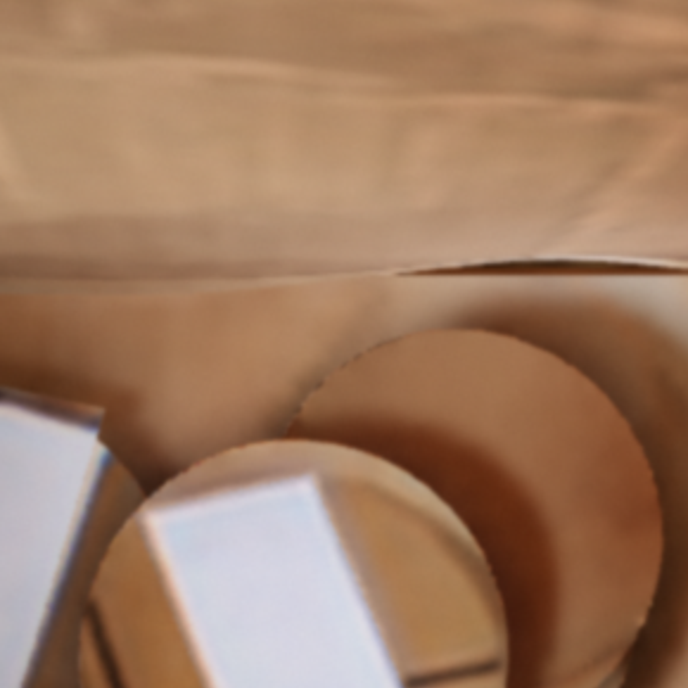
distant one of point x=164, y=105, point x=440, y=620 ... Point x=440, y=620.
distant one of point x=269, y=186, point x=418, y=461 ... Point x=418, y=461.
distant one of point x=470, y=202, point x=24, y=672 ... Point x=24, y=672.
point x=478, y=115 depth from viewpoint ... 109 millimeters.
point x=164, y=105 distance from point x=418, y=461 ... 68 millimeters.
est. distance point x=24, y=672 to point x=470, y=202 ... 77 millimeters.
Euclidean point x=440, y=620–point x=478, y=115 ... 69 millimeters.
